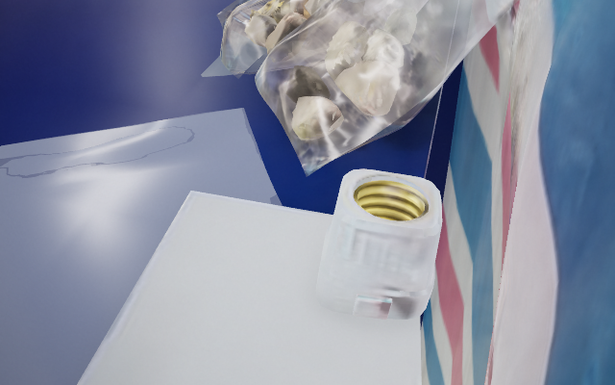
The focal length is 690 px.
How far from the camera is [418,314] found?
0.849ft

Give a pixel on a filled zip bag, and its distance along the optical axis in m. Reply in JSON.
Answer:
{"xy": [339, 97], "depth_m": 0.339}

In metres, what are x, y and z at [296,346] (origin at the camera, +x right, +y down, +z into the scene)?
(-0.004, 0.055, 0.247)

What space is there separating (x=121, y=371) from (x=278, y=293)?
0.215 ft

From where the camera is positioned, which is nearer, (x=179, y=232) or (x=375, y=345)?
(x=375, y=345)

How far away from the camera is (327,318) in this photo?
0.259m

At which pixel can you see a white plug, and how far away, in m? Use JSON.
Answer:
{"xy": [392, 217], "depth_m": 0.271}

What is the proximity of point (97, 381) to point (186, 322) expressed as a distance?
0.038 meters

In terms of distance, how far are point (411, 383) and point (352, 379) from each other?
20 millimetres

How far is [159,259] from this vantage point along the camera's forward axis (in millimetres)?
280

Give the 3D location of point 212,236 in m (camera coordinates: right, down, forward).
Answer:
(-0.040, 0.019, 0.293)

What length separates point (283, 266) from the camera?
11.05 inches

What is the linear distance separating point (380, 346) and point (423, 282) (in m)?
0.028

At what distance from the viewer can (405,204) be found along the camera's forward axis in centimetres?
26.5

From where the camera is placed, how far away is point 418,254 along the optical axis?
0.795 ft

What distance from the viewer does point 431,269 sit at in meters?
0.251

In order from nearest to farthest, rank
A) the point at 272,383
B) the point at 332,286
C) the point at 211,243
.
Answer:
the point at 272,383 → the point at 332,286 → the point at 211,243

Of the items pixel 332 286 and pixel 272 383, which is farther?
pixel 332 286

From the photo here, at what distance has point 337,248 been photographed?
9.69 inches
